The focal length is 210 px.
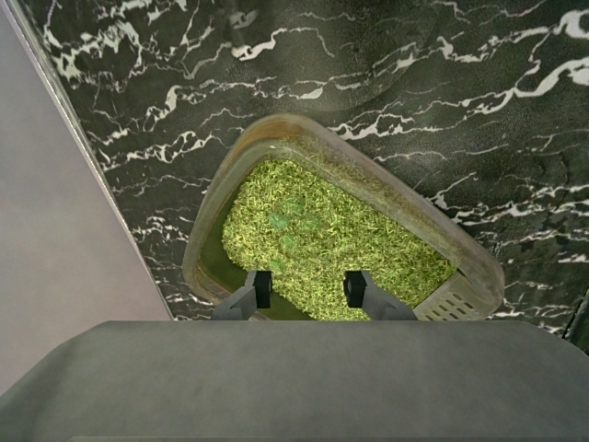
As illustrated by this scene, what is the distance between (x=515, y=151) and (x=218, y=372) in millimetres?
348

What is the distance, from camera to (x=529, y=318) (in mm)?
316

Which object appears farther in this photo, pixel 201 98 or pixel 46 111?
pixel 46 111

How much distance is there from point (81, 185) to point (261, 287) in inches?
16.61

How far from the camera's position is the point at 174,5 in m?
0.239

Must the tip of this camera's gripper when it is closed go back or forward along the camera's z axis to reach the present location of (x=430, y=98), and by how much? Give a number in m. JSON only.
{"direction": "forward", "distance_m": 0.089}

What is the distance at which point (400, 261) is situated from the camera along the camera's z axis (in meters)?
0.298

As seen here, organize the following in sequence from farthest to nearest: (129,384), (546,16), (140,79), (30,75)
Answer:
(30,75) → (140,79) → (546,16) → (129,384)

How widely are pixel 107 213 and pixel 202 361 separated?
17.66 inches

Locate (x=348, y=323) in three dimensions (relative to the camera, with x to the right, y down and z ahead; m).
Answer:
(0.023, 0.043, 0.088)

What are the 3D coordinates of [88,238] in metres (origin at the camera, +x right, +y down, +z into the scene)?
(-0.351, 0.031, 0.355)

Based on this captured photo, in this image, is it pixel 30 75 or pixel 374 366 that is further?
pixel 30 75

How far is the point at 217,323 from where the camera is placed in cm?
8.8

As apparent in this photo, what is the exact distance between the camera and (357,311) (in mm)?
336

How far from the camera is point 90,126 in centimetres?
31.8

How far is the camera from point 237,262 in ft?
1.150

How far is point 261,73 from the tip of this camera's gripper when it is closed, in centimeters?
24.6

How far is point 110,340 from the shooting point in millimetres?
80

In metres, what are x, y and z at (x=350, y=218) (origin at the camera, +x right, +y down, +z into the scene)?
(0.076, -0.003, 0.284)

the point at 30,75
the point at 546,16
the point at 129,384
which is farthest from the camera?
the point at 30,75

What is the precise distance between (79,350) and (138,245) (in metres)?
0.391

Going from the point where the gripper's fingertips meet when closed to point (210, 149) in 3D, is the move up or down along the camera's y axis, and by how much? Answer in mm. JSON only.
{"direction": "up", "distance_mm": 140}

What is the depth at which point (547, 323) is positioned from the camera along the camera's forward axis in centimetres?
31.4

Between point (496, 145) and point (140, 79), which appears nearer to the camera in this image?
point (496, 145)

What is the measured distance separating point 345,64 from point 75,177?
0.445 meters

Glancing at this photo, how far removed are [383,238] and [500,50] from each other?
22.3 centimetres

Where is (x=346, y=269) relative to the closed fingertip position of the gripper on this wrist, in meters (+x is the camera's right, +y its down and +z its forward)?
(0.070, 0.035, 0.174)
